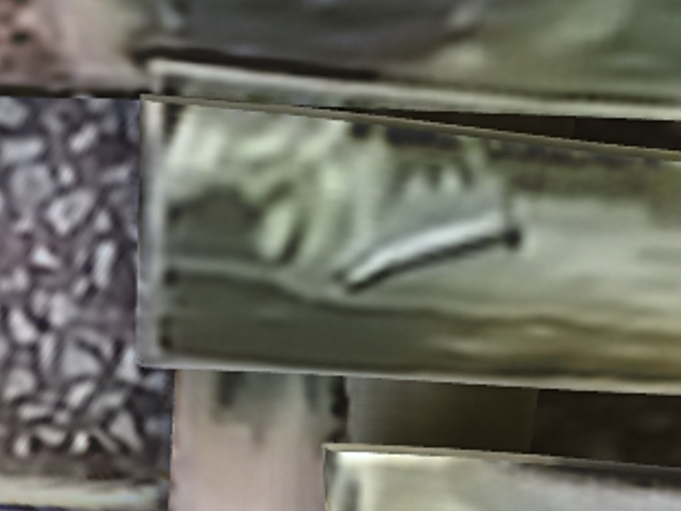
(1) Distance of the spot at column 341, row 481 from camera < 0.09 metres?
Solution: Nope
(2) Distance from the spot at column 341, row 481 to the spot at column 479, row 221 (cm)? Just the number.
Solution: 2.8
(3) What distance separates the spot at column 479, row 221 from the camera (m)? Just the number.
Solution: 0.156
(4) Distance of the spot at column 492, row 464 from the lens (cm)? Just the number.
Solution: 16.8
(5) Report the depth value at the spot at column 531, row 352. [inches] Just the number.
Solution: 6.4
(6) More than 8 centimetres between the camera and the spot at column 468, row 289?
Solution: Yep
